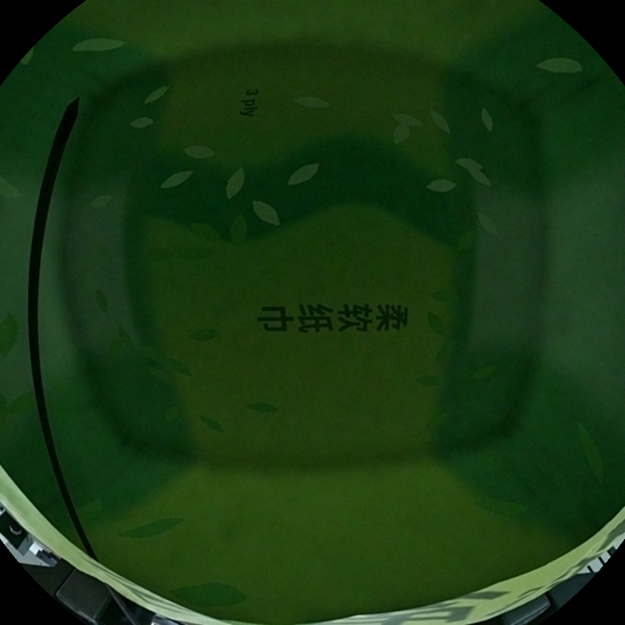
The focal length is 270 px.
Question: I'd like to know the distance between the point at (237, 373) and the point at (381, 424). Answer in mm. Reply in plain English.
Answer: Measured point to point, the point at (237, 373) and the point at (381, 424) are 40 millimeters apart.

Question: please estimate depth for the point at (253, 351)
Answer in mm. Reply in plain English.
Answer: The distance from the camera to the point at (253, 351) comes out to 61 millimeters.

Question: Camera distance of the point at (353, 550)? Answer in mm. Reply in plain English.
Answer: Measured from the camera, the point at (353, 550) is 37 millimeters away.

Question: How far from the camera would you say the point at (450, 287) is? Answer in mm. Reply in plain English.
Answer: The distance from the camera to the point at (450, 287) is 58 millimeters.

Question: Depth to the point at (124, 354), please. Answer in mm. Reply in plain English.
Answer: From where the picture was taken, the point at (124, 354) is about 62 millimeters away.

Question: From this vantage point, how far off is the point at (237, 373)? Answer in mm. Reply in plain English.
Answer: The scene depth at the point at (237, 373) is 62 millimeters.

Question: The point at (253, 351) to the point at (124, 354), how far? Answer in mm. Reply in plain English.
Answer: Measured in 3D, the distance from the point at (253, 351) to the point at (124, 354) is 39 millimeters.

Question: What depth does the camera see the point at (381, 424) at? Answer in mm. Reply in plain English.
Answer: The camera is separated from the point at (381, 424) by 66 millimeters.

